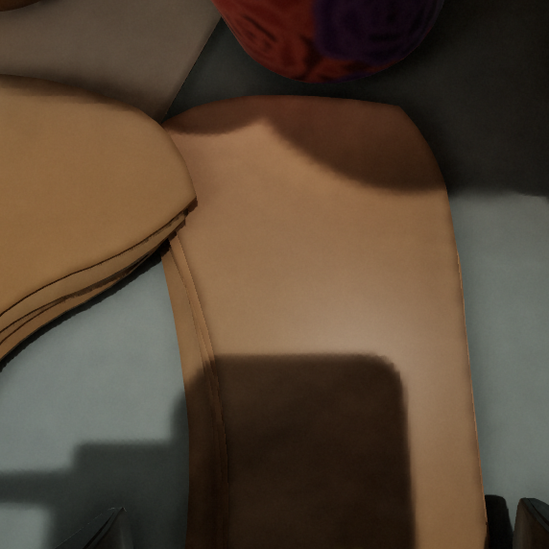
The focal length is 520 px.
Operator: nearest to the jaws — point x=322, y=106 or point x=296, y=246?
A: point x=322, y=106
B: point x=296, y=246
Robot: B: point x=296, y=246
